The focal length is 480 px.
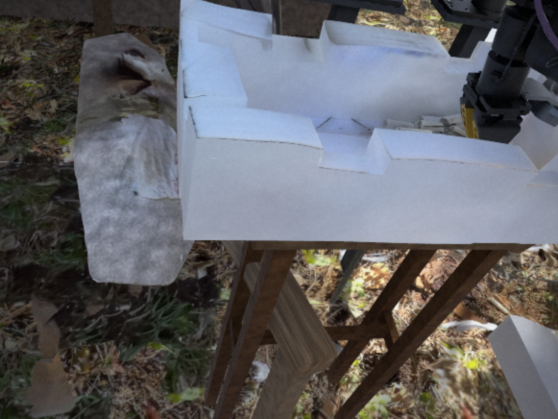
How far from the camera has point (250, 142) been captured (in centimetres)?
48.2

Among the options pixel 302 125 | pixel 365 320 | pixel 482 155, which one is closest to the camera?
pixel 302 125

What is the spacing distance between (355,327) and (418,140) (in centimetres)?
61.4

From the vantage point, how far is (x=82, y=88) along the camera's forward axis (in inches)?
43.67

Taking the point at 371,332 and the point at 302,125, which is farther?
the point at 371,332

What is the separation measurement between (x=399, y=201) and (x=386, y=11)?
0.496 meters

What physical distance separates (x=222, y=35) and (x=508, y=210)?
0.448 metres

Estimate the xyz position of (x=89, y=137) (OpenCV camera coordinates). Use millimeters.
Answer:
(-384, -145, 989)

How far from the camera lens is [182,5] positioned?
2.099 feet

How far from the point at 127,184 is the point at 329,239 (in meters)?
0.466

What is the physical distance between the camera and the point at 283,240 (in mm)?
633

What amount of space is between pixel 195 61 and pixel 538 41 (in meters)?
0.397

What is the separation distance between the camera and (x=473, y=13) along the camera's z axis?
950 millimetres

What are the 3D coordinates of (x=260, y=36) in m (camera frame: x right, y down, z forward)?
(-0.025, -0.238, 0.662)

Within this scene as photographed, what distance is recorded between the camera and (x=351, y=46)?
68.9cm

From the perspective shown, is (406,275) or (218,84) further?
(406,275)

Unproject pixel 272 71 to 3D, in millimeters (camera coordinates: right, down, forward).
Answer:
(-10, -199, 697)

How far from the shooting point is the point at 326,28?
0.706m

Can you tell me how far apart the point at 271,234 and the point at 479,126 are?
1.048 ft

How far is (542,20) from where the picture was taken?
1.619 feet

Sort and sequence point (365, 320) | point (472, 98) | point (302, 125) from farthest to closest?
point (365, 320)
point (472, 98)
point (302, 125)

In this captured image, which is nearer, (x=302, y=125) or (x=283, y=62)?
(x=302, y=125)

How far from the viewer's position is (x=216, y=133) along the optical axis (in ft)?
1.569
